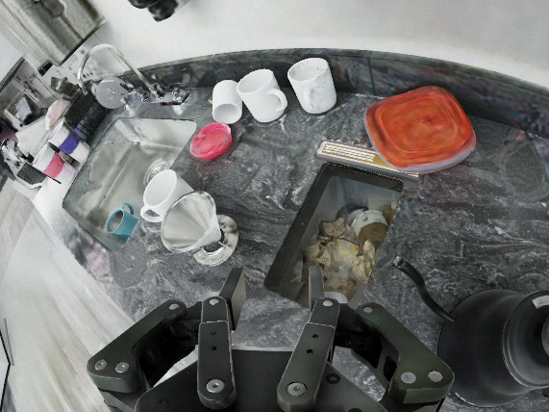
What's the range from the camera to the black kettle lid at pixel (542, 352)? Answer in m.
0.133 metres

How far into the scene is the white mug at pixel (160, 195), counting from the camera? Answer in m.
0.547 metres

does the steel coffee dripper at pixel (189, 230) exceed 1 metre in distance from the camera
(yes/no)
no

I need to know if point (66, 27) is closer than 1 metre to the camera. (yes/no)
yes

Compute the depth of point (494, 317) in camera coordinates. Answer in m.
0.194 metres

